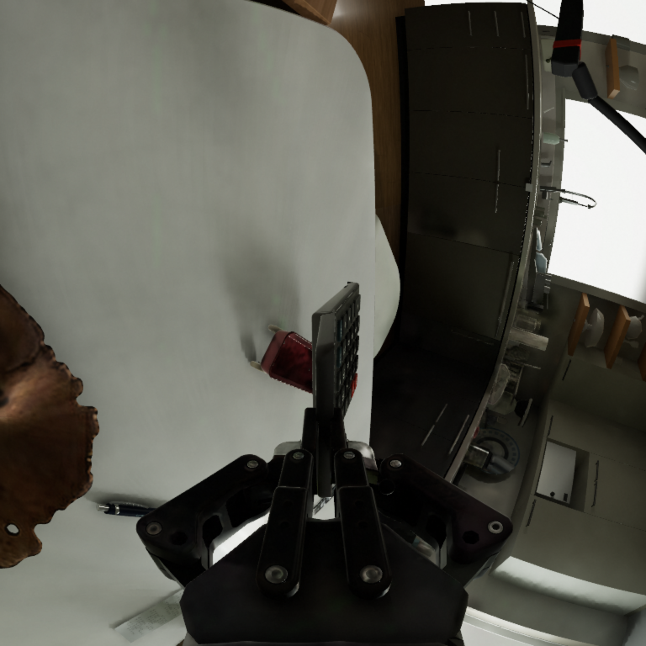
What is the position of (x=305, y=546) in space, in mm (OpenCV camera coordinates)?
(-5, 69, 84)

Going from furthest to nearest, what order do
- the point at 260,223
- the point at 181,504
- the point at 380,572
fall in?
1. the point at 260,223
2. the point at 181,504
3. the point at 380,572

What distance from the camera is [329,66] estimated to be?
289 mm

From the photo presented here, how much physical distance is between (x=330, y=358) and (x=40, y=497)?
21.4 cm

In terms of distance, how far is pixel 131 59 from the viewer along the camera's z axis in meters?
0.14

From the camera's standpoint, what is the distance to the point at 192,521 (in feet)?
0.29

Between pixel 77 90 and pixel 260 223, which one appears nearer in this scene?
pixel 77 90

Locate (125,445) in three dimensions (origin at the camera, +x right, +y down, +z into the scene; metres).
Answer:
(-0.171, 0.106, 0.232)

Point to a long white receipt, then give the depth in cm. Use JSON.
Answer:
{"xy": [161, 613], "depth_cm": 29.1}

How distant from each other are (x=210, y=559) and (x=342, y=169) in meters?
0.39

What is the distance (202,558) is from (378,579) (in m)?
0.06

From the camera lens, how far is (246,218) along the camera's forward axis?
277mm

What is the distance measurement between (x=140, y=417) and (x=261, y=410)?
0.15 meters

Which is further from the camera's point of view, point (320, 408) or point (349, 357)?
point (349, 357)

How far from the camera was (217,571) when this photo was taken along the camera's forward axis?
7.3 centimetres

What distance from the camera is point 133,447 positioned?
0.782 feet

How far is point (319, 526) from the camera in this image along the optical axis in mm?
92

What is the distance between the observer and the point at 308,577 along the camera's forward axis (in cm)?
7.3

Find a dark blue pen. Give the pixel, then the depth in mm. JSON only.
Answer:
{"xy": [110, 508], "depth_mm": 215}

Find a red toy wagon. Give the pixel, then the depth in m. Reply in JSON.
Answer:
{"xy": [293, 363], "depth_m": 0.350}
